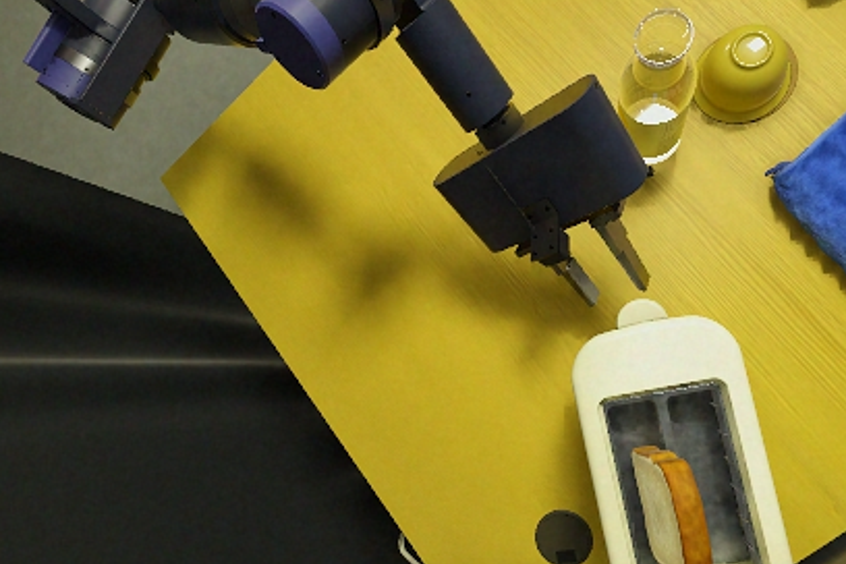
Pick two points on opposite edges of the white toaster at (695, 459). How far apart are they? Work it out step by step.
Real size: about 12.1 cm
Edges: (593, 482), (764, 445)
Apparent size = sqrt((764 - 593)^2 + (482 - 445)^2) = 175 px
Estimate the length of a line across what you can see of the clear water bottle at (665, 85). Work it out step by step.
Real size: about 6.0 cm
Edges: (620, 73), (692, 93)
Apparent size = sqrt((692 - 620)^2 + (93 - 73)^2) = 75 px
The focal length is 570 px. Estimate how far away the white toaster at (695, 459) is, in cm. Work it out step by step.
Distance = focal length * real size / apparent size = 570 * 12.1 / 175 = 39.4 cm
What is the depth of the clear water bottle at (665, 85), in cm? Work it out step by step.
Distance = focal length * real size / apparent size = 570 * 6.0 / 75 = 45.6 cm
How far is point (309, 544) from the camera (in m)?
0.962
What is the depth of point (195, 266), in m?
1.351
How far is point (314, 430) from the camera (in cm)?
122.8
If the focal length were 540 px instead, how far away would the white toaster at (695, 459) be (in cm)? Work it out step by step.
Distance = focal length * real size / apparent size = 540 * 12.1 / 175 = 37.3 cm
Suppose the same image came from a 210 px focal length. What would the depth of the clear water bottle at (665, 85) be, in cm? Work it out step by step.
Distance = focal length * real size / apparent size = 210 * 6.0 / 75 = 16.8 cm
